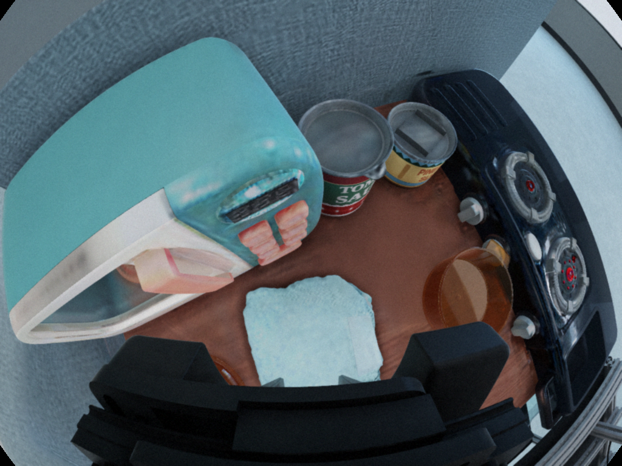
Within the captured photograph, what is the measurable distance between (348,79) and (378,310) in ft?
0.73

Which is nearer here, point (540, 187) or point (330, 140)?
point (330, 140)

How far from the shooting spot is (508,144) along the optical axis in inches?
8.76

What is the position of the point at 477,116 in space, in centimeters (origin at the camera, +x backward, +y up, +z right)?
(-23.0, 13.1, 18.7)

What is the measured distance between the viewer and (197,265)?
0.489 ft

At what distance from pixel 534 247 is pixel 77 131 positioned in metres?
0.36

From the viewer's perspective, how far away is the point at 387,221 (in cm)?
24.1

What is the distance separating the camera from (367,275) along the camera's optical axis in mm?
228

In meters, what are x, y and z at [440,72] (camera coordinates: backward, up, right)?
(-0.262, 0.208, 0.167)

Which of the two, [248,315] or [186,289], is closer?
[186,289]

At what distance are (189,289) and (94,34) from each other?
158 millimetres

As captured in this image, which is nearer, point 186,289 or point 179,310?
point 186,289

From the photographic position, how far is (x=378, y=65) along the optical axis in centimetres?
21.7

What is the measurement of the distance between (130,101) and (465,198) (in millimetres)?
280

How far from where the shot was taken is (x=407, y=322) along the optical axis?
8.59 inches

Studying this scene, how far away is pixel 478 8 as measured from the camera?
15.8cm

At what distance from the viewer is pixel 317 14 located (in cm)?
13.9
